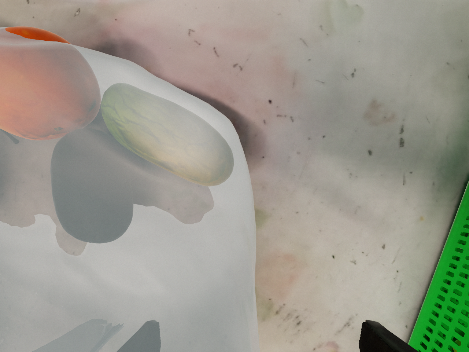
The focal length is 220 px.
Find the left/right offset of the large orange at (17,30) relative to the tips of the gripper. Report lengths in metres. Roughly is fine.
Left by 0.15 metres
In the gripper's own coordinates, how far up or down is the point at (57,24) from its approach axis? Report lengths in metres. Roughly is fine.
Up by 0.16 metres
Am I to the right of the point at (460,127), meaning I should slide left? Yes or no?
No
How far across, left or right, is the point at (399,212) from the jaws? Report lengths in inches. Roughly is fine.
Right by 6 inches
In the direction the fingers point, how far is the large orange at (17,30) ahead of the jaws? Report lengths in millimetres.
About 94 millimetres
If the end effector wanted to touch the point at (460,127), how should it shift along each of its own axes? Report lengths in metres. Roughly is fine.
Right by 0.21 metres, up by 0.07 metres, forward by 0.15 metres
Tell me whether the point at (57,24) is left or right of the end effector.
Left
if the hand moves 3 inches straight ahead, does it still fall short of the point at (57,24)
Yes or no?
Yes
